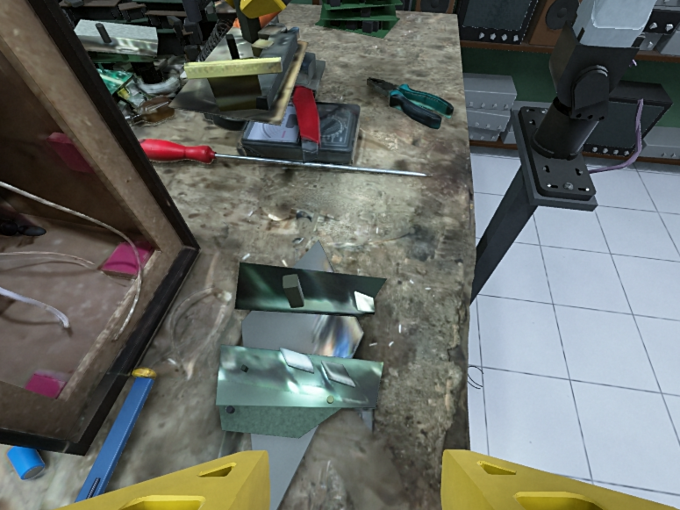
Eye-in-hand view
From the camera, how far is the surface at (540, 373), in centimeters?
approximately 112.4 cm
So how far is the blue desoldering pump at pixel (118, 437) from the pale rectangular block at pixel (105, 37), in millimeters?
approximately 531 mm
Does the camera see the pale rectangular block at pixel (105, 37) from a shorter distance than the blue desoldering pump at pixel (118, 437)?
no
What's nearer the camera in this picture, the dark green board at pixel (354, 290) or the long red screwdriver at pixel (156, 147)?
the dark green board
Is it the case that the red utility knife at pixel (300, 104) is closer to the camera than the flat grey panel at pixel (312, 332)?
no
